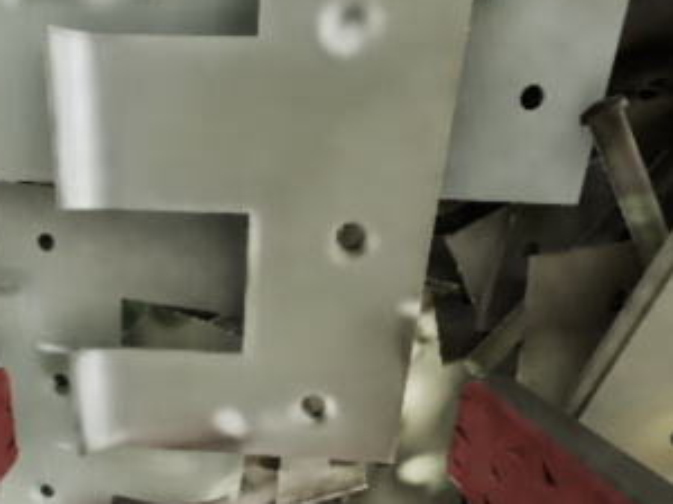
Is point (x=79, y=126) further away from the camera than point (x=548, y=330)? Write 1 for yes and 0 for no.
Answer: 0
Please compute the straight-line distance between point (x=93, y=30) and point (x=176, y=14). Answer in a sentence.
Answer: Between point (x=93, y=30) and point (x=176, y=14), the distance is 0.012 metres.
Find the distance between point (x=310, y=476) and the camera. Answer in a sentence.
Answer: From the look of it, point (x=310, y=476) is 0.092 metres from the camera.
Using depth, how far is point (x=463, y=187) from point (x=548, y=330)? Answer in a sentence.
Answer: Measured point to point, point (x=463, y=187) and point (x=548, y=330) are 0.029 metres apart.
Distance of point (x=463, y=187) from camera < 0.2 metres? Write 1 for yes and 0 for no.
Answer: 1
